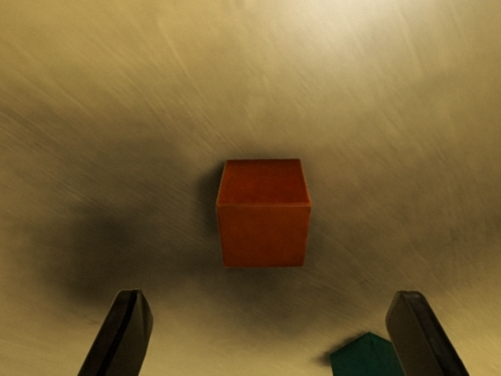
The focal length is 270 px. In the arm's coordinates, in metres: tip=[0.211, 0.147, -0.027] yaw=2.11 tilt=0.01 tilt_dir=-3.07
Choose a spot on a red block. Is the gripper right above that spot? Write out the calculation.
Red block: at (272, 213)
Where the gripper would land: (268, 241)
Error right in the image: about 0.002 m
Error up in the image: about 0.016 m
Image right, in the arm's axes = (cos(yaw), sin(yaw)) = (cos(2.11), sin(2.11)) = (-0.513, 0.858)
Image up, in the arm's axes = (-sin(yaw), cos(yaw)) = (-0.858, -0.513)
Move = error right * image right + error up * image up = 0.002 * (-0.513, 0.858) + 0.016 * (-0.858, -0.513) = (-0.015, -0.006) m
Goal = tip + move = (0.211, 0.147) + (-0.015, -0.006) = (0.196, 0.141) m
Distance to move = sqrt((-0.015)^2 + (-0.006)^2) = 0.016 m
Lined up (within 0.02 m)? 0.016 < 0.02, so yes
